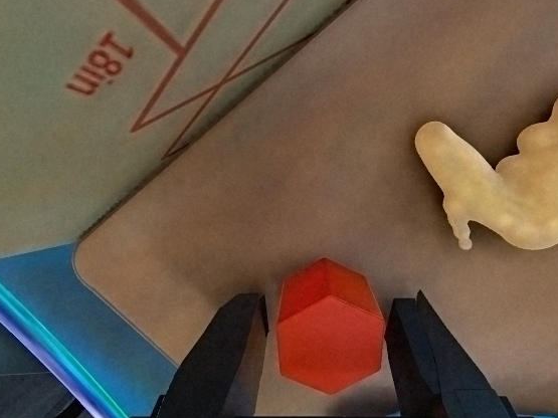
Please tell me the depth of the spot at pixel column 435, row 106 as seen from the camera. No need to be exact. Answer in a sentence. That's 3 in.
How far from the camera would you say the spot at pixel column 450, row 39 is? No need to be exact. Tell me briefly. Close to 3 in.
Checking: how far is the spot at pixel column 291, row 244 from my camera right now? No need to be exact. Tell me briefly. 4 in, roughly.
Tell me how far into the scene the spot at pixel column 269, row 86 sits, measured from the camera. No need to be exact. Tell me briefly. Maybe 4 in.
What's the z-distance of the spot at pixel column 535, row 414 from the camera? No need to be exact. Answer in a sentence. The depth is 4 in.
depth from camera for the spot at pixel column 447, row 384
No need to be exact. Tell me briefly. Close to 2 in.
